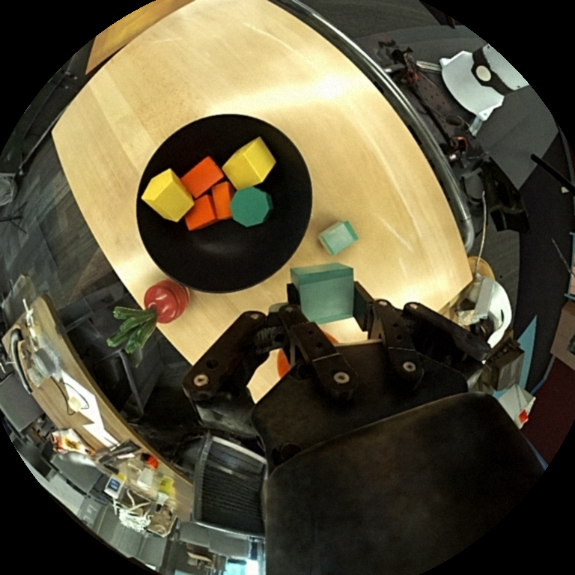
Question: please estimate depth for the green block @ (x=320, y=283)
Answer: 5.5 inches

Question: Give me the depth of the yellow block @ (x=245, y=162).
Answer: 6.8 inches

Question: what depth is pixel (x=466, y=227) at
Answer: 10.8 inches

